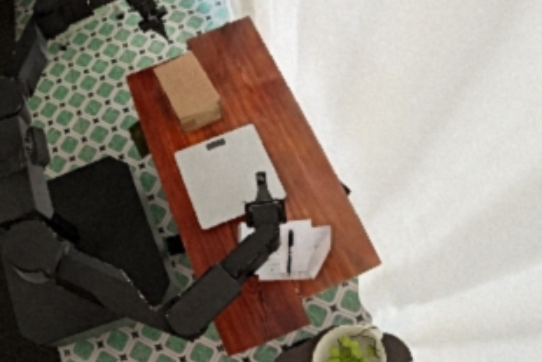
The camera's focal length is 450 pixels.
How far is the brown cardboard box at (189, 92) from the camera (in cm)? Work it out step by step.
Actual size ≈ 23.3 cm
Opposite edges: (172, 59), (206, 123)
Apparent size = √((206 - 172)² + (123 - 59)²) = 72 px
Depth = focal length × actual size / apparent size = 450 × 23.3 / 72 = 145.6 cm
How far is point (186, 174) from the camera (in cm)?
135.0
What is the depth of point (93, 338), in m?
1.581
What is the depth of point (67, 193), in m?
1.632
